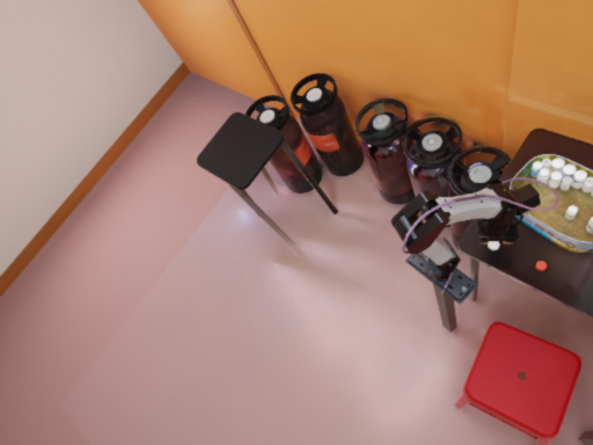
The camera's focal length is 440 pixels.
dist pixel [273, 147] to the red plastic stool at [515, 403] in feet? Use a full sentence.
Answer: The distance separating pixel [273, 147] and the red plastic stool at [515, 403] is roughly 4.2 feet.
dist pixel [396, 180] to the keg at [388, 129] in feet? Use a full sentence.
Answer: The distance separating pixel [396, 180] and the keg at [388, 129] is roughly 1.0 feet.
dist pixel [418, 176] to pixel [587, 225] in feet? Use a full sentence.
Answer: The distance separating pixel [418, 176] and pixel [587, 225] is roughly 2.3 feet.
